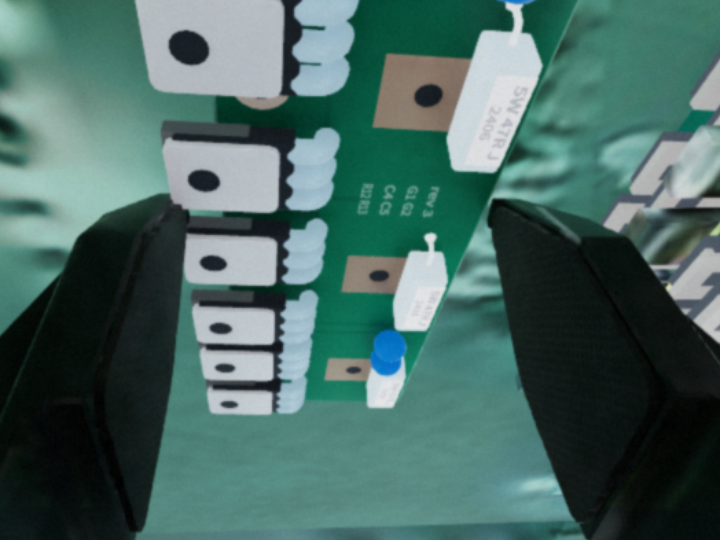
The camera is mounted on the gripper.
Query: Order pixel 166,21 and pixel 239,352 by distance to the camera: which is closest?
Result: Pixel 166,21.
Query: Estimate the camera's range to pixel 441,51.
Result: 83 mm.
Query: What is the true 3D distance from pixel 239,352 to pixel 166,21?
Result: 86 mm.
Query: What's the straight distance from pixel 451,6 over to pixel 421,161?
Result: 28 mm.
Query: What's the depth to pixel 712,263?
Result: 115 mm.
